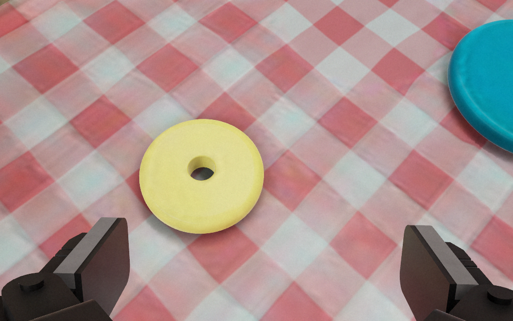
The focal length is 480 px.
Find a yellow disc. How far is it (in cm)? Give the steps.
Position in the image: (166, 186)
Edge pixels: (139, 176), (264, 176)
Apparent size = 264 - 139 = 125 px
True size ≈ 7.4 cm
Depth = focal length * true size / apparent size = 480 * 7.4 / 125 = 28.4 cm
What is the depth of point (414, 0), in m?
0.39
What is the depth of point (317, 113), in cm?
33.3
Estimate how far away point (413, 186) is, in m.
0.31
